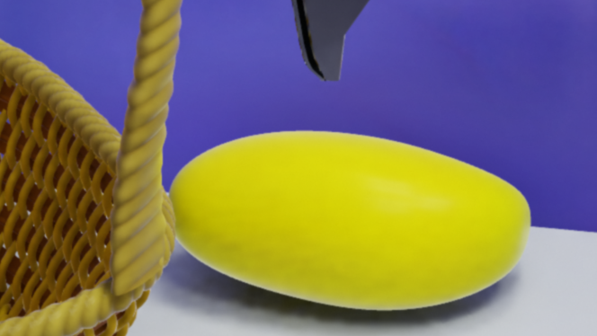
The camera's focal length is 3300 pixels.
**Between the yellow mango at (323, 241) and the spot at (4, 115), how far is it?
A: 53 millimeters
B: 77 millimeters
C: 157 millimeters
D: 110 millimeters**
D: 110 millimeters

**How far into the scene is the spot at (4, 115), counting from the camera?
A: 1045 millimeters
B: 486 millimeters**
A: 1045 millimeters

**Find the distance between the spot at (330, 163) and the spot at (9, 240).
A: 75 millimeters
B: 106 millimeters**
B: 106 millimeters

